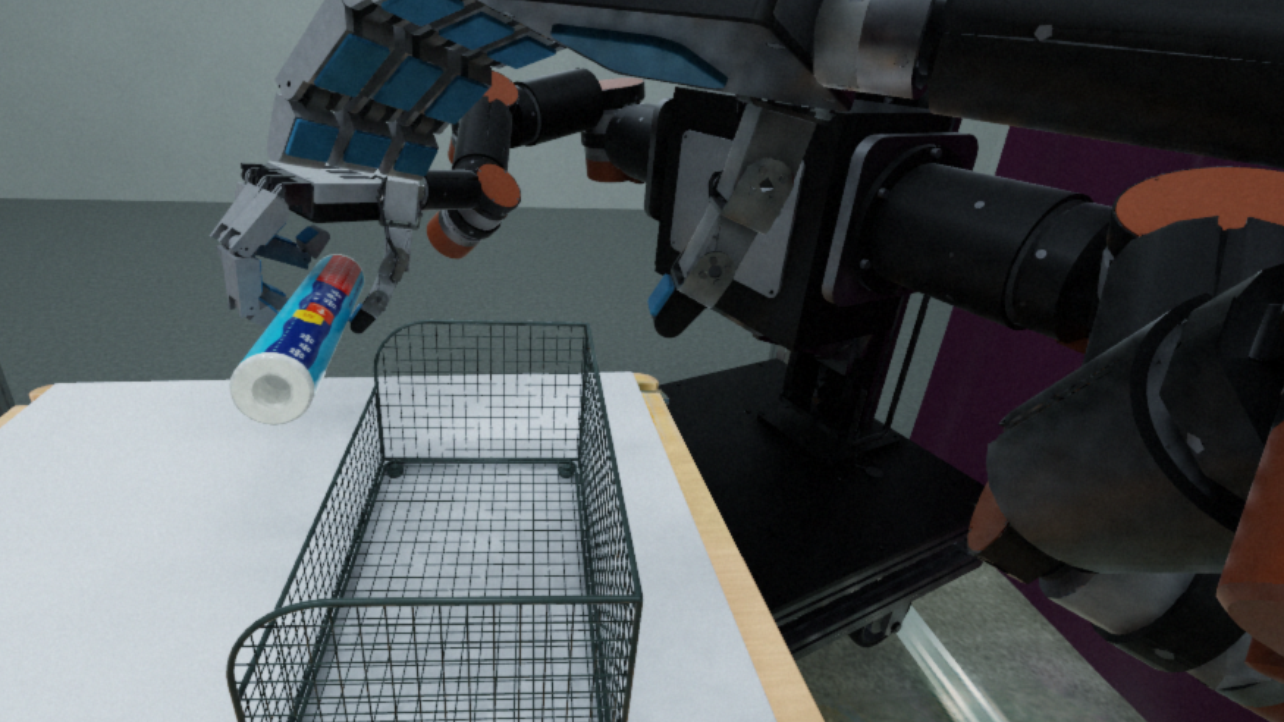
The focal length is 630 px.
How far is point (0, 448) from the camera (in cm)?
64.4
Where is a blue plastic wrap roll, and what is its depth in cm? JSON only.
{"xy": [289, 366], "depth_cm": 45.3}
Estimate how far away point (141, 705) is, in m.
0.412
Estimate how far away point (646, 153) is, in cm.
101.5
